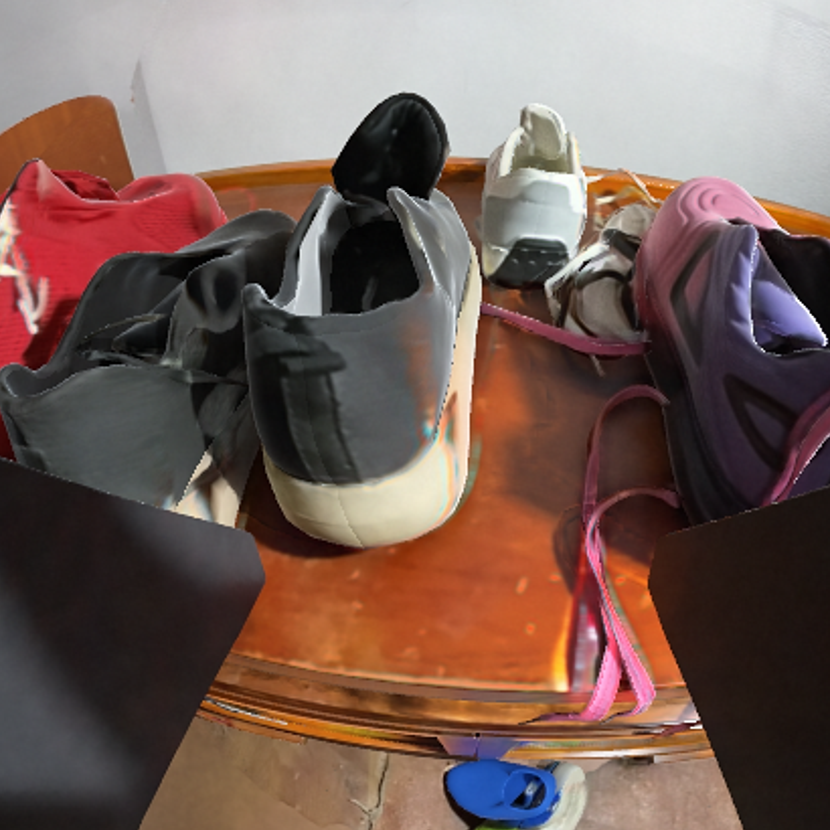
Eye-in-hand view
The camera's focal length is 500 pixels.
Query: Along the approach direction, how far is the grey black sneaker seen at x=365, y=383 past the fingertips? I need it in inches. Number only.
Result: 3.1
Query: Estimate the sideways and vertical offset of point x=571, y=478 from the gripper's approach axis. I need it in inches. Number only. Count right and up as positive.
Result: [1.9, -2.5]
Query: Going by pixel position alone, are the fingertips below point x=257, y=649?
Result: no
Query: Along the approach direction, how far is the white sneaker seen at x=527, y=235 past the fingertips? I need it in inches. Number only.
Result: 10.2
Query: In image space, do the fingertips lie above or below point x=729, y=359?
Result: below
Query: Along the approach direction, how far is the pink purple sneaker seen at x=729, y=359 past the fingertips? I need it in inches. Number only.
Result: 4.8
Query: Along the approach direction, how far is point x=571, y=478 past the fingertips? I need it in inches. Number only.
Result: 5.4
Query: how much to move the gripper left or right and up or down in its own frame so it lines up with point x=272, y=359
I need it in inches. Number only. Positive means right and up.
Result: [-2.4, 0.7]
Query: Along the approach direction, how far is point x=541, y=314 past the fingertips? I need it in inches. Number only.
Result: 10.1
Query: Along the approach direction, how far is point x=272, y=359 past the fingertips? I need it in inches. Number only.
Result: 2.8
